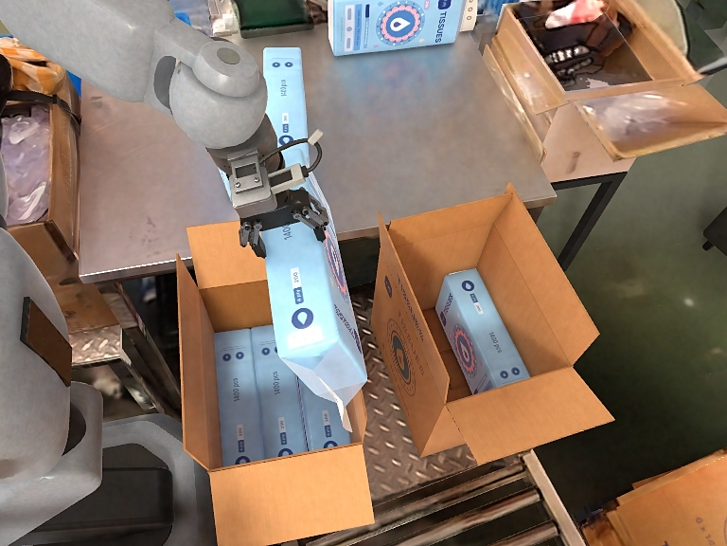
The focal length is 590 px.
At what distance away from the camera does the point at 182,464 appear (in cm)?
147.7

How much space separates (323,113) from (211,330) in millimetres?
592

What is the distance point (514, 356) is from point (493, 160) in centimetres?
45.9

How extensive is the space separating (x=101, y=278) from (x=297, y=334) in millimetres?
627

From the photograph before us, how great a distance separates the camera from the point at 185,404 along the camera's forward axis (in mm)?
896

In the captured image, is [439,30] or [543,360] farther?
[439,30]

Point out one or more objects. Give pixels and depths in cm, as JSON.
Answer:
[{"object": "brown cardboard box", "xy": [544, 350], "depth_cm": 118.3}, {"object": "metal roller", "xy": [485, 514], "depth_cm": 127.2}, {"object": "light blue tissue pack", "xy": [250, 445], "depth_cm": 115.9}]

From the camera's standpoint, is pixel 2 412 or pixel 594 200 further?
pixel 594 200

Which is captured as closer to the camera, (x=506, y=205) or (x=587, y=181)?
(x=506, y=205)

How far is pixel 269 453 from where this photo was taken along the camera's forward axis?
1152 mm

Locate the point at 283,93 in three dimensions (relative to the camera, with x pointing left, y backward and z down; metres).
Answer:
(0.168, -1.236, -0.377)

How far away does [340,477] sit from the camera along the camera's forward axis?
3.230 ft

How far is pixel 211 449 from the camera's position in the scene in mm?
1018

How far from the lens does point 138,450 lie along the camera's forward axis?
4.874 ft

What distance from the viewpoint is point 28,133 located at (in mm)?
1265

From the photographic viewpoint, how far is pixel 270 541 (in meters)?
0.952

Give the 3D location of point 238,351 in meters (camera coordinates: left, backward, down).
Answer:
(0.270, -1.265, 0.168)

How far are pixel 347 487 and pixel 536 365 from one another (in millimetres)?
492
